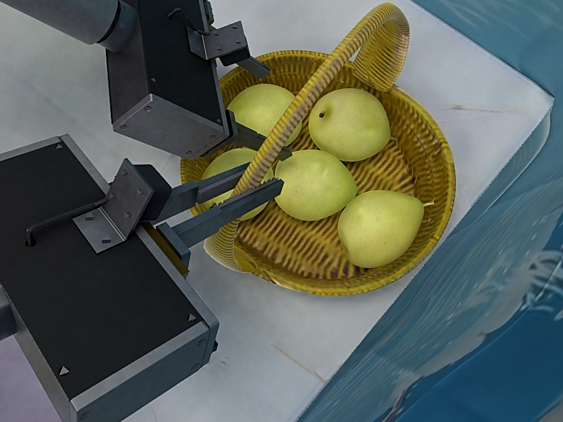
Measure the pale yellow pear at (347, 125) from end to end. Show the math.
True span: about 7.9 cm
Opposite edges: (314, 142), (383, 107)
Span in pixels = sqrt((383 - 314)^2 + (142 - 107)^2) = 77 px
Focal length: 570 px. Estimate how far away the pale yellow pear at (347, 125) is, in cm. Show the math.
Depth = focal length * true span / span in pixels = 570 * 7.9 / 77 = 58.5 cm
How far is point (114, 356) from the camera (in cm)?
25.9
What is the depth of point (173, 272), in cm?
29.7
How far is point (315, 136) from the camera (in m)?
0.589
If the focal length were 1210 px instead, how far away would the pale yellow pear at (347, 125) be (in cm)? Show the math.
Depth = focal length * true span / span in pixels = 1210 * 7.9 / 77 = 124.1 cm
